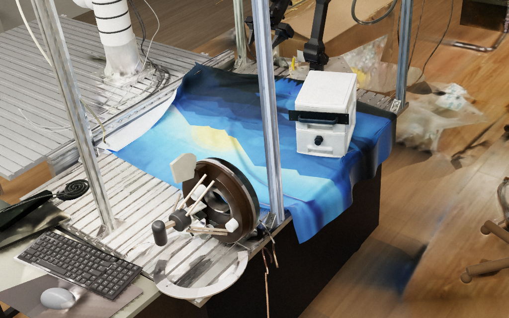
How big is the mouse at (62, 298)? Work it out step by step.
True size ≈ 9.3 cm
Endpoints: (40, 298), (76, 298)
Apparent size = 76 - 40 = 36 px
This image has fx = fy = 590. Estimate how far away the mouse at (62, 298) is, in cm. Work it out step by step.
Depth = focal length × true size / apparent size = 590 × 9.3 / 36 = 152.4 cm
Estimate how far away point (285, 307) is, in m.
2.121
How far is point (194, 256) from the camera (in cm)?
165.7
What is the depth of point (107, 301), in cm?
155.4
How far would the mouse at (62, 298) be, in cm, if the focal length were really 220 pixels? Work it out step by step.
Depth = focal length × true size / apparent size = 220 × 9.3 / 36 = 56.8 cm
